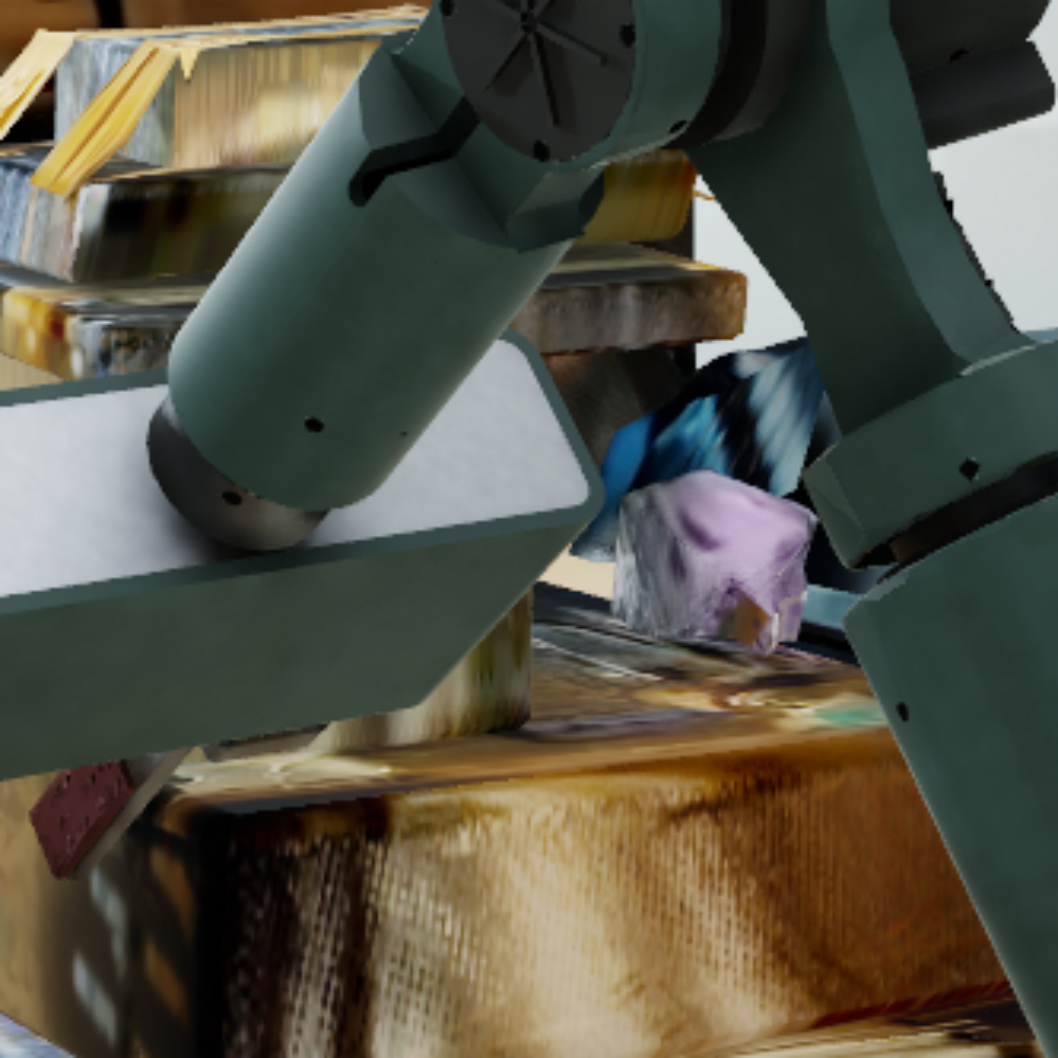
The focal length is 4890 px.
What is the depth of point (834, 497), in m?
0.799
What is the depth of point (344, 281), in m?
0.834
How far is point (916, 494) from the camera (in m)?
0.785
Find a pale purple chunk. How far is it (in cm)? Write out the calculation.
Location: (722, 551)
Endpoints: (616, 538), (803, 575)
Apparent size = √((803 - 616)² + (575 - 538)²) = 191 px
True size ≈ 5.4 cm
Distance = focal length · true size / apparent size = 4890 · 5.4 / 191 = 138.3 cm
